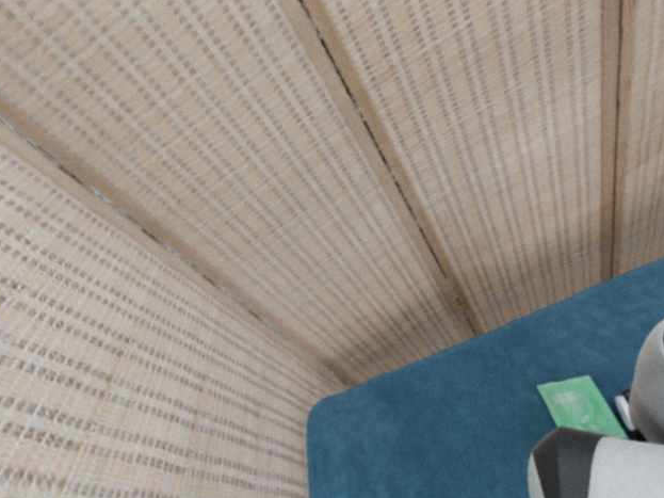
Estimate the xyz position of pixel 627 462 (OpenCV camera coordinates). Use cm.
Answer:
(19.7, 13.7, 20.4)

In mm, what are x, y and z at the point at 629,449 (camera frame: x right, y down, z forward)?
(206, 134, 212)

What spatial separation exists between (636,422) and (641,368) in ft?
0.330

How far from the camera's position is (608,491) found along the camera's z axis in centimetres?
19.6

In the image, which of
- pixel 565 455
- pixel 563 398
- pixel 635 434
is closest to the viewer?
pixel 565 455

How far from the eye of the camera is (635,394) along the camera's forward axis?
275 millimetres

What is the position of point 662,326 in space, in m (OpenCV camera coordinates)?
(0.232, 0.052, 0.210)

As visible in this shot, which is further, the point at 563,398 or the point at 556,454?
the point at 563,398

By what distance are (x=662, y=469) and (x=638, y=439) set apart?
0.424 ft

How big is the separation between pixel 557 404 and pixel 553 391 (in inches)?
0.84

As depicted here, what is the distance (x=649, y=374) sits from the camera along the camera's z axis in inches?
8.63

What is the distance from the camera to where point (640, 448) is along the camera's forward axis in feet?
0.695

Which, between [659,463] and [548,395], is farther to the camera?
[548,395]

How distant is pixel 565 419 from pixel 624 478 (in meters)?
0.431

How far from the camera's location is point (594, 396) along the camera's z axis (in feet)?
1.753

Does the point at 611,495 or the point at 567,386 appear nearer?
the point at 611,495

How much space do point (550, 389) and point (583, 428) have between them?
67 millimetres

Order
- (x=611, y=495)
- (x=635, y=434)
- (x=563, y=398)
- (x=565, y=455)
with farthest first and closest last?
(x=563, y=398), (x=635, y=434), (x=565, y=455), (x=611, y=495)

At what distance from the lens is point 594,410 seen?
52.3 cm

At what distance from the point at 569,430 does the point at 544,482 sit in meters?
0.047

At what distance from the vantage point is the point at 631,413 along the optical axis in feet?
0.972

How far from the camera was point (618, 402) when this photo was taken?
1.604 feet

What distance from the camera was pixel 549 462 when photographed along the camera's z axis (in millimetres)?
223
